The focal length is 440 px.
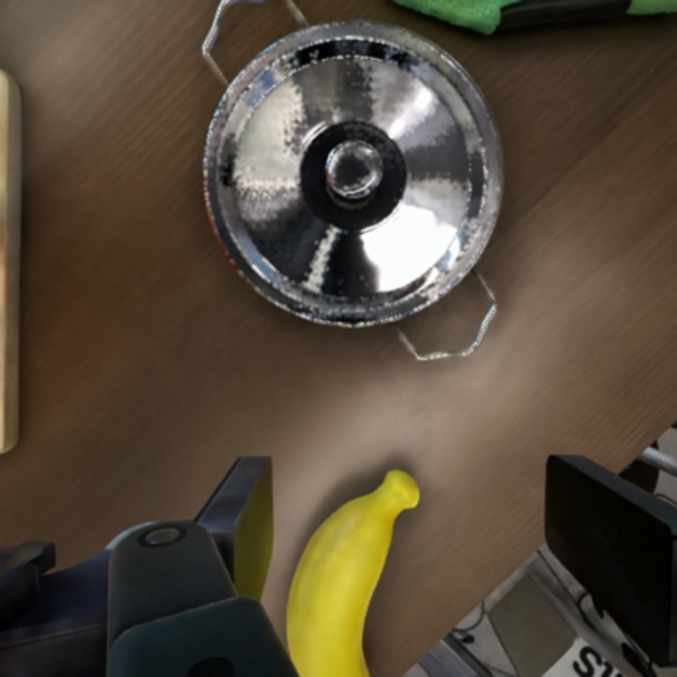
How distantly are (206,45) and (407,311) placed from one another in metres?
0.11

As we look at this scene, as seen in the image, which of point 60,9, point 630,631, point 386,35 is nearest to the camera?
point 630,631

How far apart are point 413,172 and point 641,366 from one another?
12.7cm

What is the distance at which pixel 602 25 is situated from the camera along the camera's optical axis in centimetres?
17.5

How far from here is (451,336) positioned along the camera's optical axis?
182 millimetres

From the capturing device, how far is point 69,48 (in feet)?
0.56

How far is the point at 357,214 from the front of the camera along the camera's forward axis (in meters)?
0.15

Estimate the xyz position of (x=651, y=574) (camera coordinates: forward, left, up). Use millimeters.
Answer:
(67, -47, -36)

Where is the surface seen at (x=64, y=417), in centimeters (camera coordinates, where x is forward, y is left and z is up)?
(18.0, 11.2, -3.2)

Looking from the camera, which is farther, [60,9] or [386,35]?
[60,9]

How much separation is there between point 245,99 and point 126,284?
85mm

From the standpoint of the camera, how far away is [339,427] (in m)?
0.18

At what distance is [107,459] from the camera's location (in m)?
0.18

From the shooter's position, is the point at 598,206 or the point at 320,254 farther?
the point at 598,206

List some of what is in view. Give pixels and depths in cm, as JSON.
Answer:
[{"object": "yellow banana", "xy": [325, 643], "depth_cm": 15.6}, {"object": "pot", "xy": [431, 356], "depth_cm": 15.6}]

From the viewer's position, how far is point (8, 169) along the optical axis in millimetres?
167

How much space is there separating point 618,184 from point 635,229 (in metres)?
0.02

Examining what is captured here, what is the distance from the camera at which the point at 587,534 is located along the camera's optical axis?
84mm
